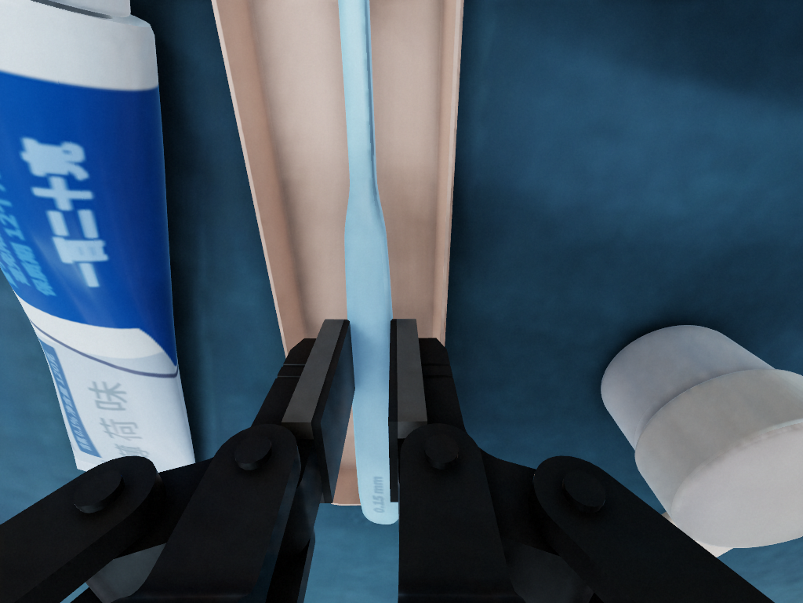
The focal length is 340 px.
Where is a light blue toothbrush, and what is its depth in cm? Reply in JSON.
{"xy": [371, 372], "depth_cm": 9.2}
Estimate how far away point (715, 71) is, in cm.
8.8
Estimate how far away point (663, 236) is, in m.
0.109
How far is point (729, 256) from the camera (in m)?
0.112
